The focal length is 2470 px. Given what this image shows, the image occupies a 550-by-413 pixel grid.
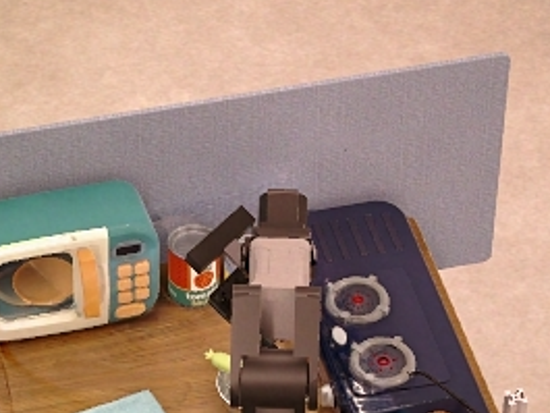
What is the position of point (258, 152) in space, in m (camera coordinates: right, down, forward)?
(-0.021, -0.069, 3.150)

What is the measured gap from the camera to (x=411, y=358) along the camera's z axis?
3025mm

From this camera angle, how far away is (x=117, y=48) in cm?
459.7

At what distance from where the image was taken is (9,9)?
467.8 centimetres

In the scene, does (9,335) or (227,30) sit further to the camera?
(227,30)

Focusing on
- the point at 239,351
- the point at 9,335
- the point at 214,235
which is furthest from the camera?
the point at 9,335

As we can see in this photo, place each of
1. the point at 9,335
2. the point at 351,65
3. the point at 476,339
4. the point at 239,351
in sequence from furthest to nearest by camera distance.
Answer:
the point at 351,65
the point at 476,339
the point at 9,335
the point at 239,351

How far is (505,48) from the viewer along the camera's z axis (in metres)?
4.61

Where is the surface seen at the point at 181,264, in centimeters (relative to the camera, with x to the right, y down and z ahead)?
(-11.8, 7.3, 311.3)

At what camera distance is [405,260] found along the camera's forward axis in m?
3.16

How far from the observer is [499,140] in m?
3.24

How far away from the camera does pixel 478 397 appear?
9.821 feet

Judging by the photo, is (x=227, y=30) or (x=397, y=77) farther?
(x=227, y=30)

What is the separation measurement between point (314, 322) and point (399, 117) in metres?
0.71

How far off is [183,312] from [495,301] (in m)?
1.09

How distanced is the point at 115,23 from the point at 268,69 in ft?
1.04

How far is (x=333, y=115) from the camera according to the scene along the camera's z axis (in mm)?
3138

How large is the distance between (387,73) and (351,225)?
0.22 meters

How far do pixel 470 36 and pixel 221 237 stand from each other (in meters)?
1.85

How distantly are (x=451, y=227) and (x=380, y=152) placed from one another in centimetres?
19.1

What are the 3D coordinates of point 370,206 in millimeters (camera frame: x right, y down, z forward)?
(125, 0, 3237)

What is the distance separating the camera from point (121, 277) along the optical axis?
3.08 meters

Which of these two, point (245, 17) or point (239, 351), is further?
point (245, 17)
